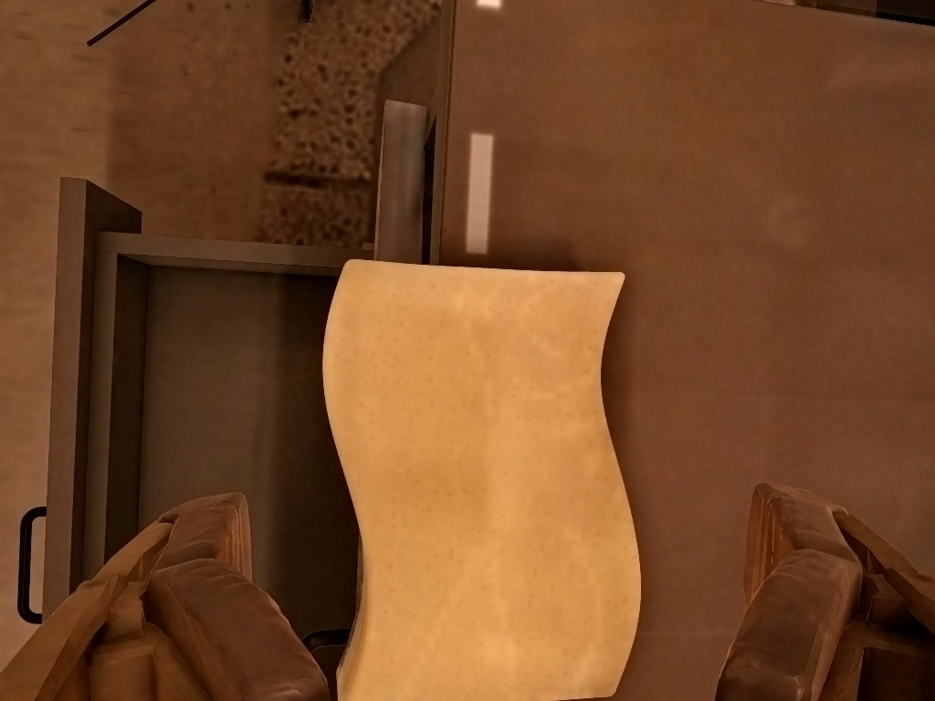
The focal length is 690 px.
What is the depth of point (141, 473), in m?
0.635
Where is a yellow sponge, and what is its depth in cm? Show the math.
Position in the image: (478, 585)
Endpoints: (348, 484), (620, 472)
Size in pixels = sqrt((620 - 348)^2 + (484 - 472)^2) = 272 px
Actual size: about 6.7 cm
Depth = focal length * actual size / size in pixels = 690 * 6.7 / 272 = 17.0 cm
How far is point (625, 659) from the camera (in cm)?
17.3
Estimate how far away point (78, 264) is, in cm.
51.6
